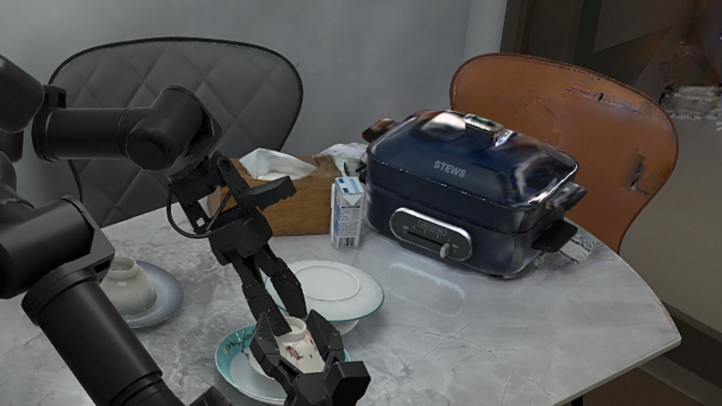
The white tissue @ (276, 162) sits 10.3 feet from the camera.
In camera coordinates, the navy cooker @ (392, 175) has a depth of 10.2 feet.
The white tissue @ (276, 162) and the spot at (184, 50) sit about 1.4 feet from each other.
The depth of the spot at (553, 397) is 9.2 feet.
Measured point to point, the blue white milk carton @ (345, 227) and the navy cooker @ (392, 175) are 0.4 feet apart.
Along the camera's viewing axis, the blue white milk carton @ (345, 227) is 10.2 feet out.
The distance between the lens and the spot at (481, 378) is 9.3 feet.
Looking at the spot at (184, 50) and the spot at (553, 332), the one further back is the spot at (184, 50).
